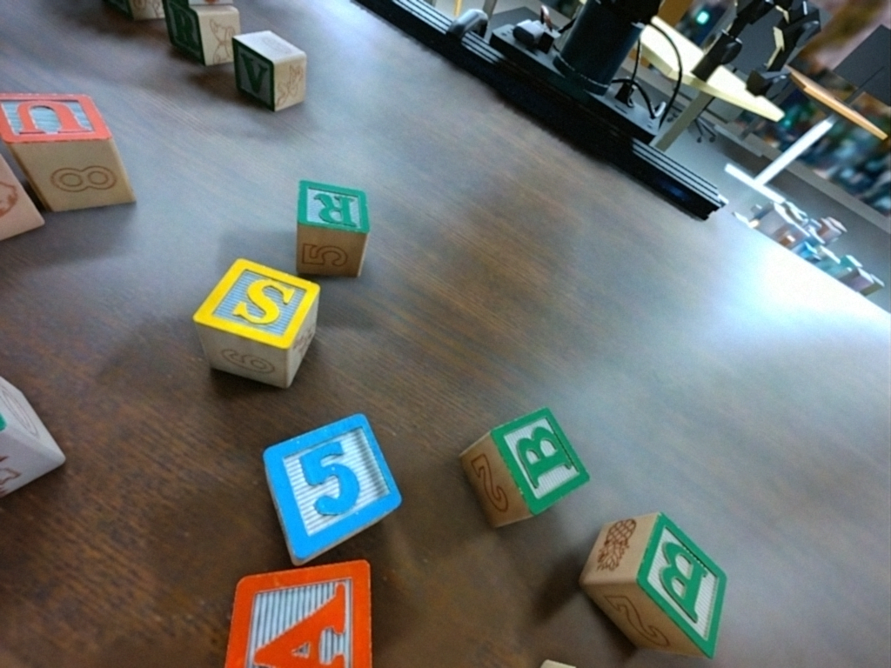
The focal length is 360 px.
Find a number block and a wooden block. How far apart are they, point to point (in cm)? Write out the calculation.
Number block: pixel (312, 488), depth ≈ 9.8 cm
Wooden block: pixel (240, 328), depth ≈ 11.5 cm
Difference in the image plane ≈ 5.3 cm
Depth difference = 11.5 - 9.8 = 1.7 cm
Distance = √(difference in the image plane² + depth difference²) = √(5.3² + 1.7²) = 5.6 cm
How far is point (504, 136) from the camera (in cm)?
34.0
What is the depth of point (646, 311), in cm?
25.8
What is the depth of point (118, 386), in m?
0.121
